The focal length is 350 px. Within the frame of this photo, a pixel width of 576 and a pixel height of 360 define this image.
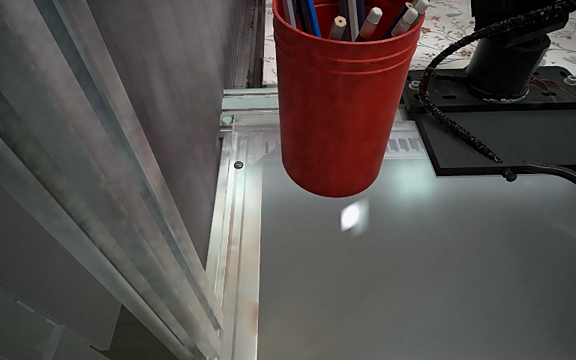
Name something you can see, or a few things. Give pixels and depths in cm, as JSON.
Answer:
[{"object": "white-capped cylinder", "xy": [403, 28], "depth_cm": 20.4}]

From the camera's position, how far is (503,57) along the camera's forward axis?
13.46 inches

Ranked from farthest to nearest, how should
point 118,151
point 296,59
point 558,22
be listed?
point 558,22 > point 296,59 > point 118,151

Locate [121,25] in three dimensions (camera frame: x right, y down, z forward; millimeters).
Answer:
(-77, -72, 162)

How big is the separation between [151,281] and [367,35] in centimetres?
17.2

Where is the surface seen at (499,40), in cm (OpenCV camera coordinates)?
(19.9, -13.1, 32.6)

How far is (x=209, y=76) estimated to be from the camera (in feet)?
1.177

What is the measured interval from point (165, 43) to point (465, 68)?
0.338m

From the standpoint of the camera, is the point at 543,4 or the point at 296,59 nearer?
the point at 296,59

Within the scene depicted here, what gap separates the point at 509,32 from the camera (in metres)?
0.316

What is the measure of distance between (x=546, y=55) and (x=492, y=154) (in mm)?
260

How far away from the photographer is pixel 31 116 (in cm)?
7.5

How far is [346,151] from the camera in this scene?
271 mm

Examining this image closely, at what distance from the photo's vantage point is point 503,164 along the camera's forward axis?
330 mm

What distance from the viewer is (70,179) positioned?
92 millimetres

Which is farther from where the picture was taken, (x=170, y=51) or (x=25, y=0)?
(x=170, y=51)

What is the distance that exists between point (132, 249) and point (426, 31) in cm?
53.9

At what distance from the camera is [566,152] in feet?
1.113
